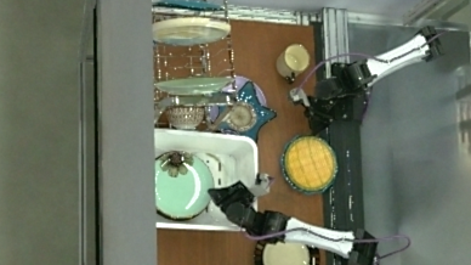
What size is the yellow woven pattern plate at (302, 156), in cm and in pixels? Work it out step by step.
Real size ≈ 17.5 cm
Edge pixels: (291, 144), (328, 182)
Size in pixels = √((328 − 291)² + (182 − 144)²) = 53 px
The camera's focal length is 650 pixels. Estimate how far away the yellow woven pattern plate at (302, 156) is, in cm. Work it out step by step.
Distance from the camera = focal length × real size / size in pixels = 650 × 17.5 / 53 = 214.6 cm
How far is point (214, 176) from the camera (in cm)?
203.5
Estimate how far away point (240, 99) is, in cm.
209.9
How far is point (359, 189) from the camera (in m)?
2.199
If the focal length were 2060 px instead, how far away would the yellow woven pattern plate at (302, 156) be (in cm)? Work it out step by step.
Distance from the camera = focal length × real size / size in pixels = 2060 × 17.5 / 53 = 680.2 cm
